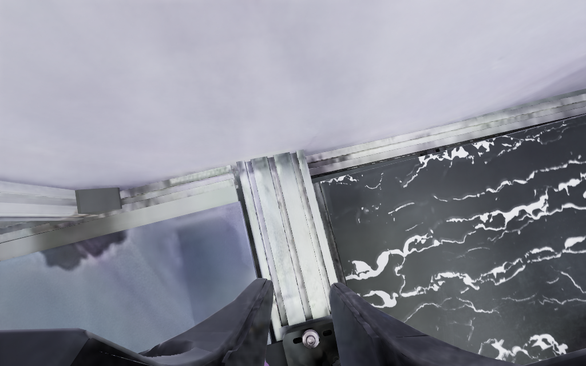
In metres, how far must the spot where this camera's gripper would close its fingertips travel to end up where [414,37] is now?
0.156

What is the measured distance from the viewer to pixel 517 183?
0.333 m

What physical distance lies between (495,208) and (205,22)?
0.374 m

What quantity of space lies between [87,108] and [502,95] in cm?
42.8

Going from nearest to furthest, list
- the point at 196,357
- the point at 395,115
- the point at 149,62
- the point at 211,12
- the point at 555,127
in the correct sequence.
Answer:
the point at 196,357, the point at 211,12, the point at 149,62, the point at 395,115, the point at 555,127

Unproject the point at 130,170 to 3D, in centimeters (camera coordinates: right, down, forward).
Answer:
(-18.1, -1.4, 29.5)

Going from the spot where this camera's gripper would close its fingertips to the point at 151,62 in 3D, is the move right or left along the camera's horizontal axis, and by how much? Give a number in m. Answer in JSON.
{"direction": "left", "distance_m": 0.075}

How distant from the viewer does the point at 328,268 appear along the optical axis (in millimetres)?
326

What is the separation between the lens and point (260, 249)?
0.329 meters

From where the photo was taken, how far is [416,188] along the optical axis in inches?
13.12

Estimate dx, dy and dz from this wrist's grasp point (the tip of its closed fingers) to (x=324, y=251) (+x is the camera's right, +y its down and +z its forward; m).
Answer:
(0.036, 0.042, 0.207)

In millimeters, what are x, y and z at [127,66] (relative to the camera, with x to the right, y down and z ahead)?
(-83, -59, 133)

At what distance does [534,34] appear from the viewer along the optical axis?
0.661ft

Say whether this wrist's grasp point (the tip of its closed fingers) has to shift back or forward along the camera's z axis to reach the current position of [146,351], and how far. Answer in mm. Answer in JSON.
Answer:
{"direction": "back", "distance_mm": 69}

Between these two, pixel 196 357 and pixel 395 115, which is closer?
pixel 196 357

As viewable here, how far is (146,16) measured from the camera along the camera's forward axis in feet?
0.354

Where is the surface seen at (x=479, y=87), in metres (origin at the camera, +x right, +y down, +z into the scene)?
(0.197, -0.101, 0.280)

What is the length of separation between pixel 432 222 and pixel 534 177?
0.143 metres

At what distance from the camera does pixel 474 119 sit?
0.382 meters

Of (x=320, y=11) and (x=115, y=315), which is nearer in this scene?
(x=320, y=11)

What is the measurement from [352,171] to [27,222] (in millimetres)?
450

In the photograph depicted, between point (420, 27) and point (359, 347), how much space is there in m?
0.169

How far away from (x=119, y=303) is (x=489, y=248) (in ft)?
1.482

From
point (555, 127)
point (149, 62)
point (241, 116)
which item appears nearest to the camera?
point (149, 62)

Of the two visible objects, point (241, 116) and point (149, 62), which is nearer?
point (149, 62)

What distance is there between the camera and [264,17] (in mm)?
122

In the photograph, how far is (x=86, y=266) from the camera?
32.6 centimetres
